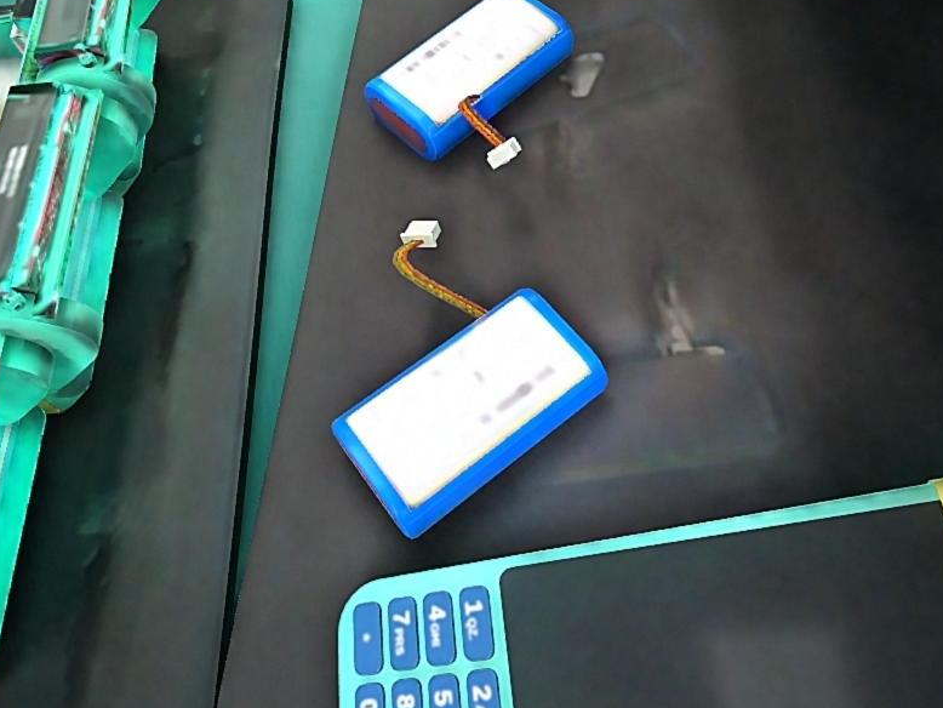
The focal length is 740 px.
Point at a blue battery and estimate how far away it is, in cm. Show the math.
Location: (515, 44)
Opposite edges: (408, 144), (569, 26)
Span in pixels = √((569 - 408)² + (144 - 26)²) = 200 px
Physical span ≈ 7.0 cm
Distance = focal length · physical span / span in pixels = 740 · 7.0 / 200 = 25.9 cm
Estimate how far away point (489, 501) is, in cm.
19.5
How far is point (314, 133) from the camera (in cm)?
28.4
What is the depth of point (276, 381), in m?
0.23
